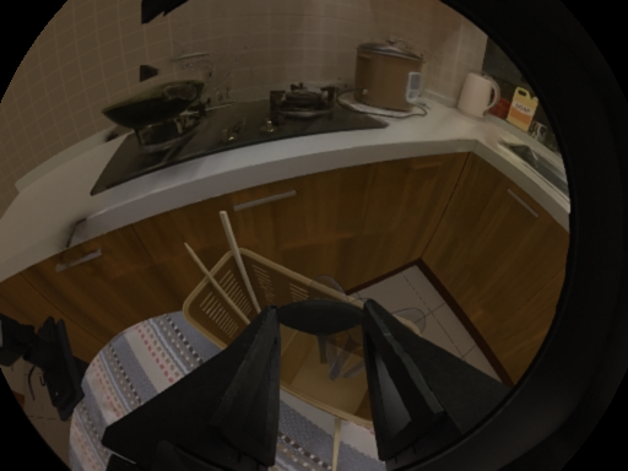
Tell me the up/down offset of the chopstick at (337, 432) relative to the end effector's line of sight in the wrist image. Measure in mm.

240 millimetres down

Tell me whether the chopstick at (337, 432) is left or right of the end effector.

right

From this vantage point, how far off is the chopstick at (337, 432)? Measure in mm.

217 millimetres

